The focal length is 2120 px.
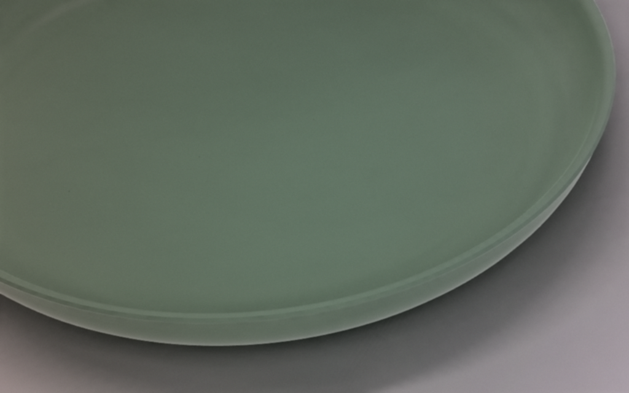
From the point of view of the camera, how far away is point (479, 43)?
0.622m

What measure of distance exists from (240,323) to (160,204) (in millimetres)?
76

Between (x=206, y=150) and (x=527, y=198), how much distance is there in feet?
0.304

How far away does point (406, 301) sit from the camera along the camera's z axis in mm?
522

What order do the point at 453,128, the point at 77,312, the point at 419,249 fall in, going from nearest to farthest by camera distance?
the point at 77,312 < the point at 419,249 < the point at 453,128

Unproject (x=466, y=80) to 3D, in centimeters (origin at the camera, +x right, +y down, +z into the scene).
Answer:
(4.4, -3.3, 61.0)

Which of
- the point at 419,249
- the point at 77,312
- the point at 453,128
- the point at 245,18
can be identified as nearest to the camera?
the point at 77,312

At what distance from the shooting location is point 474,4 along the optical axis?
2.076ft

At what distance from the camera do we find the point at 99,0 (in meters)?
0.649

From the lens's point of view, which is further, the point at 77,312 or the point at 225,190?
the point at 225,190

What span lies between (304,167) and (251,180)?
0.050ft

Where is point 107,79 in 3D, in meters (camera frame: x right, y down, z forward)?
(-0.061, -0.034, 0.621)

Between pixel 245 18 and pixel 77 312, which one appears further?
pixel 245 18

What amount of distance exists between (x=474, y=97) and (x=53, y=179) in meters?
0.121

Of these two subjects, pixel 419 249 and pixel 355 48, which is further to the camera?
pixel 355 48

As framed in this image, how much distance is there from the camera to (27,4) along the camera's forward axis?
0.641m

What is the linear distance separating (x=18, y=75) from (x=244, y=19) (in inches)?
2.75

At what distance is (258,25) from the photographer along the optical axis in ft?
2.087

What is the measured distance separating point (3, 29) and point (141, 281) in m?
0.117

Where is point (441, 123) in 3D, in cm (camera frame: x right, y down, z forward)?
(3.6, -2.1, 59.6)

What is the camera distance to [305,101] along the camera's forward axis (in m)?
0.607

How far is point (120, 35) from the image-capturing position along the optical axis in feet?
2.090

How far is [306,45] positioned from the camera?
2.058 ft
